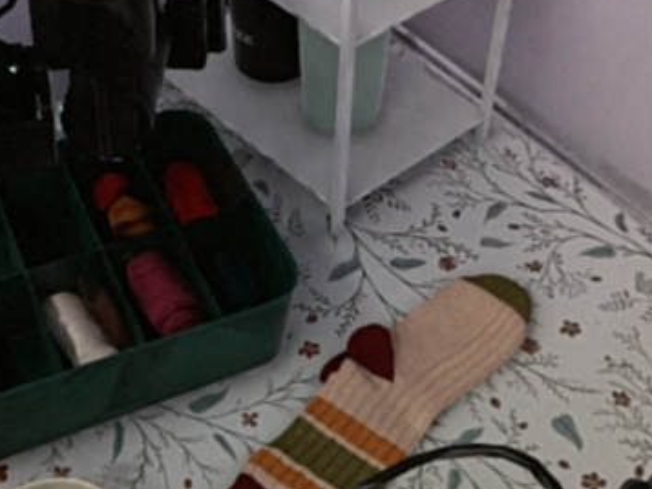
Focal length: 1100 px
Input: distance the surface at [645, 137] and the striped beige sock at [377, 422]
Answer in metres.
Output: 0.386
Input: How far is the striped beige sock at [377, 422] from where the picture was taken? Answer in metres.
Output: 0.816
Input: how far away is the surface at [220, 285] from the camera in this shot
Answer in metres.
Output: 0.875
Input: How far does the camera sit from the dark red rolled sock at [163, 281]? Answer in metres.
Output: 0.834
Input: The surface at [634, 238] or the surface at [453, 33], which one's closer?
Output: surface at [634, 238]
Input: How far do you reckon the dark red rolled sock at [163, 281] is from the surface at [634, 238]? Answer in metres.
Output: 0.419
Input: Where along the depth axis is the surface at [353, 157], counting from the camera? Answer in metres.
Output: 0.982
